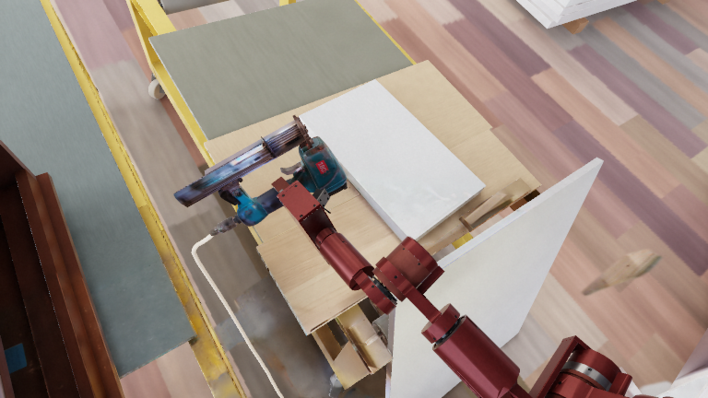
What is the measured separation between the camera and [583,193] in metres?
0.97

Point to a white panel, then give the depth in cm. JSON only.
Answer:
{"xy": [417, 182], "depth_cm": 95.3}

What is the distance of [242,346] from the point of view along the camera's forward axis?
1322mm

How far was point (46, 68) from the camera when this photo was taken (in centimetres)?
102.6

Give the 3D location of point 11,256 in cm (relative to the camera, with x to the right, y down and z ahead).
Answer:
(-62.5, 10.5, 73.3)

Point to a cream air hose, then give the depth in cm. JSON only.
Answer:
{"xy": [238, 325], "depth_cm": 94.2}

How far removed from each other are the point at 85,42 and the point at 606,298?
2548 millimetres

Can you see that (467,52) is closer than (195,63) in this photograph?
No

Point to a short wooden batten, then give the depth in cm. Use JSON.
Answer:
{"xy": [472, 216], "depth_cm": 95.3}

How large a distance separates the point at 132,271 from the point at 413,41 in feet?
6.34

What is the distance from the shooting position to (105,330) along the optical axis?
74.7 cm

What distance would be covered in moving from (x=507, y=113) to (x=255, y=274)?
148.9 centimetres

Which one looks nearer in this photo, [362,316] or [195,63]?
[362,316]

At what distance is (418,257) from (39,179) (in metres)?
0.79

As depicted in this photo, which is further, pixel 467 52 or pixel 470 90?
pixel 467 52

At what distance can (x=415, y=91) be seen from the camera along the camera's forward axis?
3.821ft

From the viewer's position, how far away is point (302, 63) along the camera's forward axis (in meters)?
1.17

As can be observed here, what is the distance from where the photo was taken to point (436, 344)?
54.2cm

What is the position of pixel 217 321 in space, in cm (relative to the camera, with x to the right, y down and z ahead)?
(-46.0, 41.0, 134.9)

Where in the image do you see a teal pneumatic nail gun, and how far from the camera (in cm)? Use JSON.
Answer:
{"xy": [218, 178], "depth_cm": 66.9}

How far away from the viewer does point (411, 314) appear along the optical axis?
762 mm
